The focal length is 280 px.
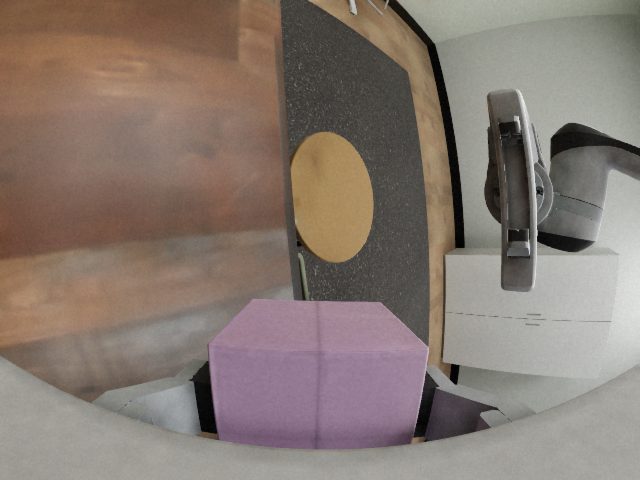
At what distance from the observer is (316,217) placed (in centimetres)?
63.5

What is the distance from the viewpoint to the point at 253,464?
28mm

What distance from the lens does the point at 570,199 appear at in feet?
0.850

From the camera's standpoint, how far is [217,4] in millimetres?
186

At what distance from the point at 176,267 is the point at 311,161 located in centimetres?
49.4

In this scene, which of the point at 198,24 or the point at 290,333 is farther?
the point at 198,24

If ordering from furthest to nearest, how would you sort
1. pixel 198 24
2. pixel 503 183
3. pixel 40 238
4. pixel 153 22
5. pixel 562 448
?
pixel 503 183 → pixel 198 24 → pixel 153 22 → pixel 40 238 → pixel 562 448

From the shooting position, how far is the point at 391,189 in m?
1.827

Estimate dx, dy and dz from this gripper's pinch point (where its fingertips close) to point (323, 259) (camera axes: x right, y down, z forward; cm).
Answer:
(1.0, -0.3, 57.0)

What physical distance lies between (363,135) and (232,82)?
1506mm

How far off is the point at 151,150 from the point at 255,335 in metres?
0.163

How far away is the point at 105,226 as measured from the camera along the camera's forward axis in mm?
141

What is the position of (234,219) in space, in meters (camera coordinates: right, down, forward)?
(-0.067, -0.016, 0.214)

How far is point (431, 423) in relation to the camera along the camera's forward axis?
0.064 m

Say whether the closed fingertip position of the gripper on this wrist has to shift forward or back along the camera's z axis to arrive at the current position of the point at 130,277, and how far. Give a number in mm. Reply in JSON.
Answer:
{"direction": "forward", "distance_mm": 70}

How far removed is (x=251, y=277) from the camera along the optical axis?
0.739ft

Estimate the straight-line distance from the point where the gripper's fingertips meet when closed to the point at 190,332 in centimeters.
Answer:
13.7

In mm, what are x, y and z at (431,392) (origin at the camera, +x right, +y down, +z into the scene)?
(30, 42, 65)

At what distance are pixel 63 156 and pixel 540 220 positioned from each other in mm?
431

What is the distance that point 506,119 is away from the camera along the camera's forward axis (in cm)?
17.6

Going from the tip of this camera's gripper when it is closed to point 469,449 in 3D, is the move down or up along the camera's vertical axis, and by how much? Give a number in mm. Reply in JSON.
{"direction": "up", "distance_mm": 17}

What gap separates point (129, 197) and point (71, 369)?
12.0cm

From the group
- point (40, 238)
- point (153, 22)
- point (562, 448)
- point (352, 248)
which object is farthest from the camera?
point (352, 248)

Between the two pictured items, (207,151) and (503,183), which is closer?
(207,151)

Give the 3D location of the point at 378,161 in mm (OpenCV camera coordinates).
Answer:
(369, -495, 1711)

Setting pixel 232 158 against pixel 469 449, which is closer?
pixel 469 449

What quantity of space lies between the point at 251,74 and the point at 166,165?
119 millimetres
